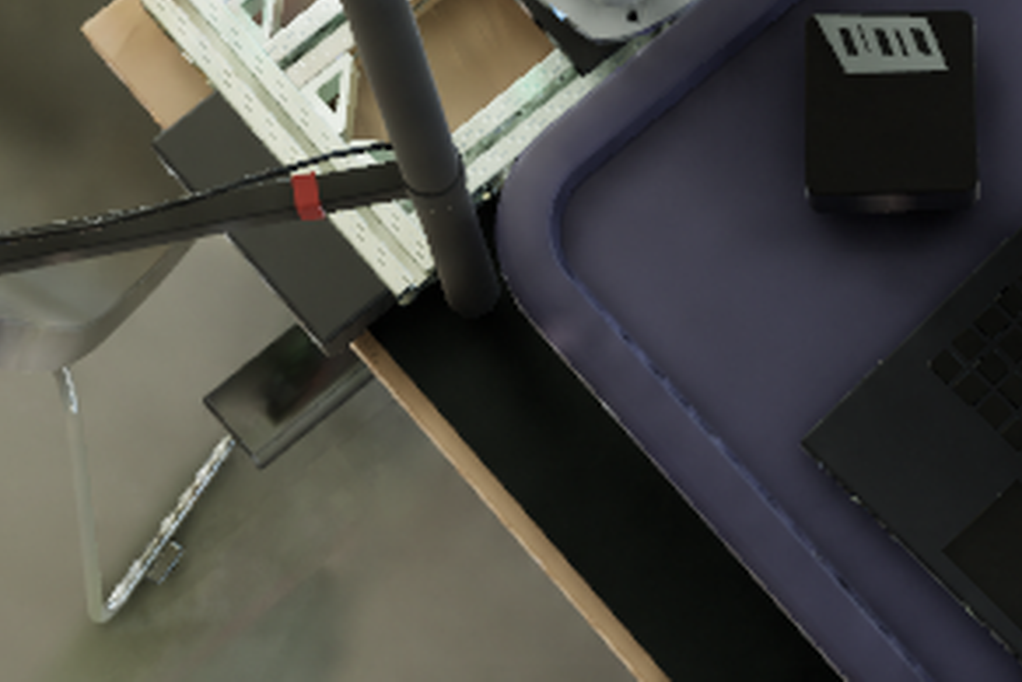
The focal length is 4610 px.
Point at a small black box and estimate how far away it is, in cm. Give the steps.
Location: (904, 85)
Edge pixels: (892, 10), (892, 209)
Size in pixels = 209 - 10 = 199 px
Real size ≈ 11.5 cm
Distance = focal length · real size / size in pixels = 4610 · 11.5 / 199 = 266.4 cm
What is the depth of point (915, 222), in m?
2.653
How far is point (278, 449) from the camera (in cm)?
364.7
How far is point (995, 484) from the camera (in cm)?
259.2
